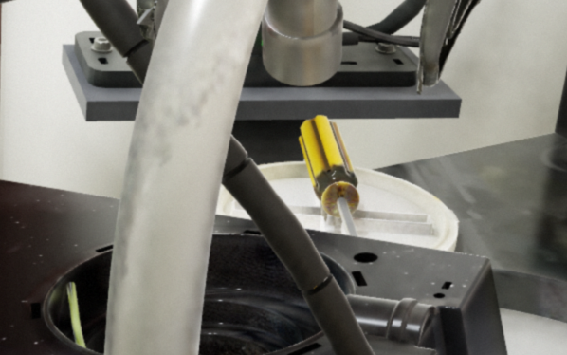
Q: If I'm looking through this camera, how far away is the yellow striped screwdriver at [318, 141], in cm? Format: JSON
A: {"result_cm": 70}
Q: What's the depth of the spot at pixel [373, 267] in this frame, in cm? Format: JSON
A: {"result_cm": 52}
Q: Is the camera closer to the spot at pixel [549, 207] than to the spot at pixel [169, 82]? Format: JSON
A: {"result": false}
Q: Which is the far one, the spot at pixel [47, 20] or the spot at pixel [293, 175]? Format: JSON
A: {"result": "spot at pixel [47, 20]"}
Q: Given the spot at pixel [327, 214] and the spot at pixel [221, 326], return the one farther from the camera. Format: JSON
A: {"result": "spot at pixel [327, 214]"}
